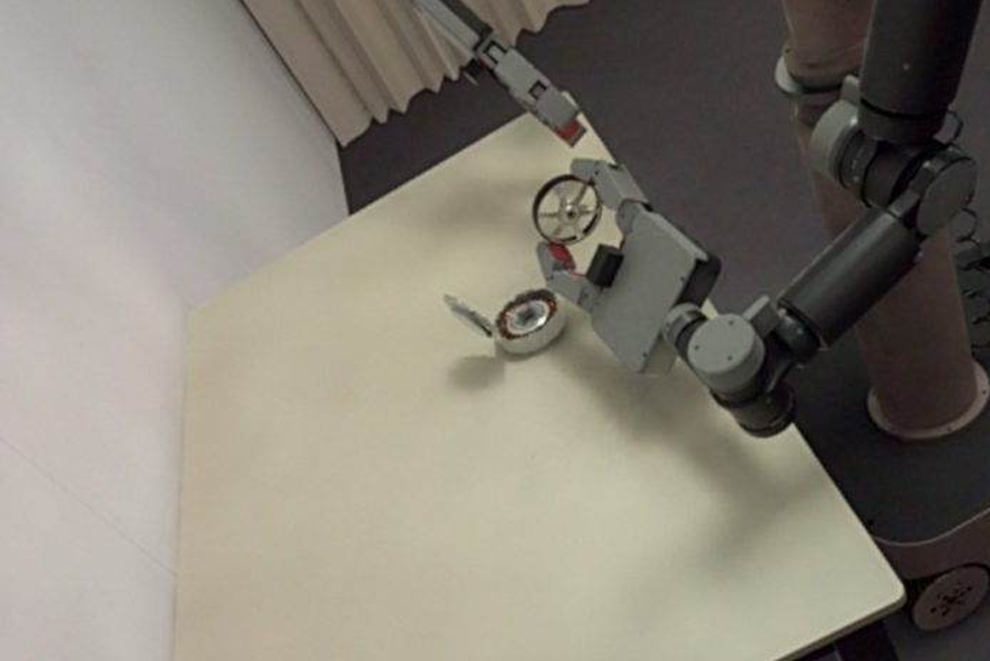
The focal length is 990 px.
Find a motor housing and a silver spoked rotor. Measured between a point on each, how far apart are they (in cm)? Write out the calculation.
Motor housing: at (512, 324), depth ≈ 130.4 cm
Silver spoked rotor: at (572, 209), depth ≈ 118.3 cm
Offset across the image ≈ 14.3 cm
Depth offset = 130.4 - 118.3 = 12.1 cm
Distance = sqrt(offset across the image^2 + depth offset^2) = sqrt(14.3^2 + 12.1^2) = 18.7 cm
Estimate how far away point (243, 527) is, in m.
1.32
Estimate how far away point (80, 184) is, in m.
1.66
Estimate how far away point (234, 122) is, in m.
2.76
